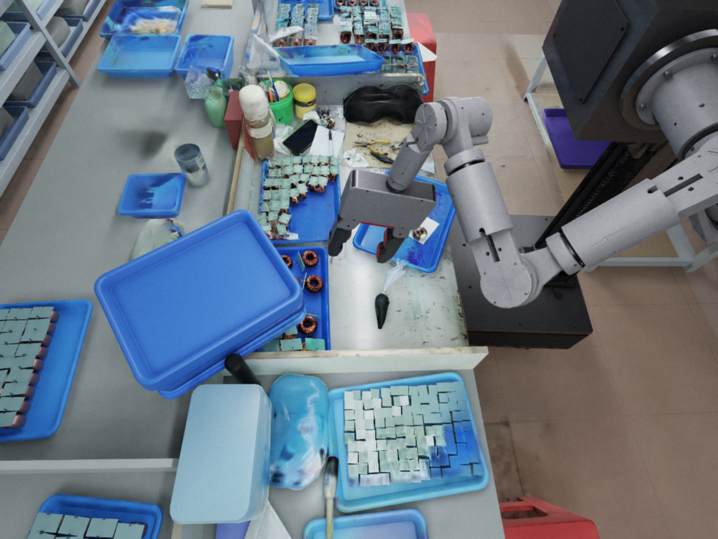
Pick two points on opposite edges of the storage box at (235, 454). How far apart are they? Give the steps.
Real span ≈ 17.2 cm
Edges: (180, 451), (270, 457)
Span in the image = √((270 − 180)² + (457 − 451)²) = 90 px
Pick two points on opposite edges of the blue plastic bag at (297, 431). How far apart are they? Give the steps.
Real span ≈ 11.9 cm
Edges: (272, 431), (328, 431)
Span in the image = 328 − 272 = 56 px
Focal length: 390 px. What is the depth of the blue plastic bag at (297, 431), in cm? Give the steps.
Distance from the camera = focal length × real span ÷ span in the image = 390 × 11.9 ÷ 56 = 82.9 cm
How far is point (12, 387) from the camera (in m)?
0.861
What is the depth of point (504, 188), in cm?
223.5
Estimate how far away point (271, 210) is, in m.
1.151
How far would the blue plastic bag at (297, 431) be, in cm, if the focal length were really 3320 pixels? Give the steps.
Distance from the camera = focal length × real span ÷ span in the image = 3320 × 11.9 ÷ 56 = 705.5 cm
